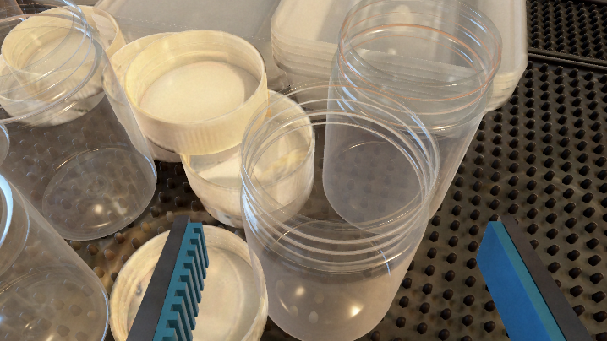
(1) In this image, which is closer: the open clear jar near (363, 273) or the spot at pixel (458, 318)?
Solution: the open clear jar near (363, 273)
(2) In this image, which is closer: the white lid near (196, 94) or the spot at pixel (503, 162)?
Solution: the white lid near (196, 94)
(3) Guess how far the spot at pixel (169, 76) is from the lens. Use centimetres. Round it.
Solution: 21 centimetres
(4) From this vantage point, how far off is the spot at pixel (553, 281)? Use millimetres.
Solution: 102 millimetres
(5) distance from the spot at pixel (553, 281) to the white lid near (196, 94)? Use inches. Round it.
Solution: 6 inches
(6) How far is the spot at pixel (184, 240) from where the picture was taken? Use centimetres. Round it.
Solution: 11 centimetres
